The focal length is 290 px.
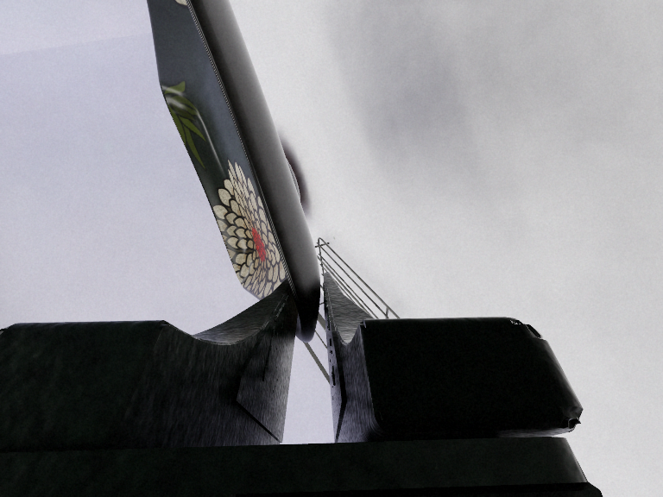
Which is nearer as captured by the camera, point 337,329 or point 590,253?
point 337,329

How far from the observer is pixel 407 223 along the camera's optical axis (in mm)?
318

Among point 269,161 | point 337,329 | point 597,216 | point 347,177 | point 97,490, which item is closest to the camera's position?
point 97,490

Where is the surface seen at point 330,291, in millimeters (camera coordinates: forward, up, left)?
(108, -16, 0)

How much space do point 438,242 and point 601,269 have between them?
0.423ft

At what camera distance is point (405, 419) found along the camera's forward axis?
0.081 ft

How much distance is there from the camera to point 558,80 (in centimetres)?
15.2

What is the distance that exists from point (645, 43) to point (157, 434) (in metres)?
0.21

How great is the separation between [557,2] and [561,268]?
152 millimetres

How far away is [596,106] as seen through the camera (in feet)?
0.47

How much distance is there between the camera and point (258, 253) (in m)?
0.25

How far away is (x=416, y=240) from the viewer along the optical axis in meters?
0.32

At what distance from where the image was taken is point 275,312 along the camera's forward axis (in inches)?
3.49

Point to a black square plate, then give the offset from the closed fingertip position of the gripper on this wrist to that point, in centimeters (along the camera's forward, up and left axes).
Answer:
(249,214), offset (9.2, 3.7, 5.6)

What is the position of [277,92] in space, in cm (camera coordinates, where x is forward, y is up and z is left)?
(45.9, 25.0, 8.7)

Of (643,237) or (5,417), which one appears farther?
(643,237)

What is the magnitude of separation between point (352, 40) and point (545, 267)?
0.26 m

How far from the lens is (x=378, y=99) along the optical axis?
27.3 cm
